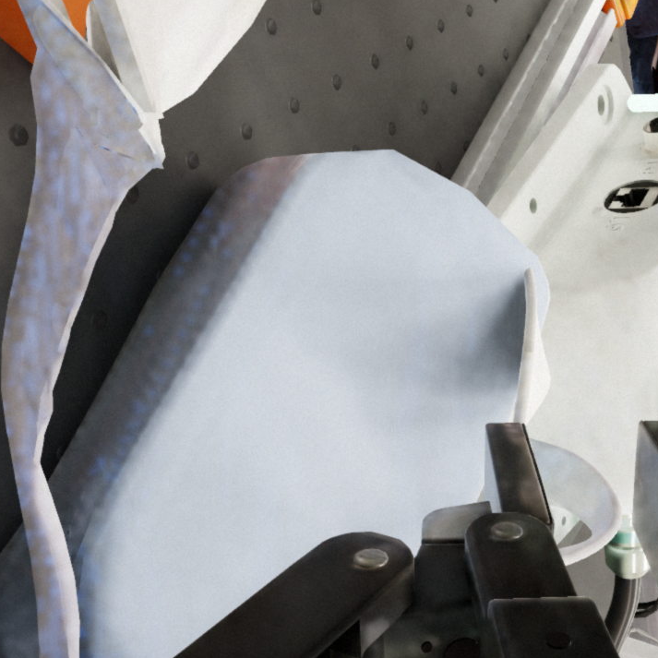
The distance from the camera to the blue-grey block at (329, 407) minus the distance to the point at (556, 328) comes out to -0.113 metres.
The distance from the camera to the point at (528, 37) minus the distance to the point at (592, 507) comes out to 0.215 metres.
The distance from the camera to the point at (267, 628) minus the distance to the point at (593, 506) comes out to -0.128 metres.
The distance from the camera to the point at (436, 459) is 0.216 metres.
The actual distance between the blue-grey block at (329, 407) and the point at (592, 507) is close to 0.078 metres.
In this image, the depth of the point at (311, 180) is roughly 0.211 metres.
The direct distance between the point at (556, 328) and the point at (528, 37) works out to 0.190 metres.
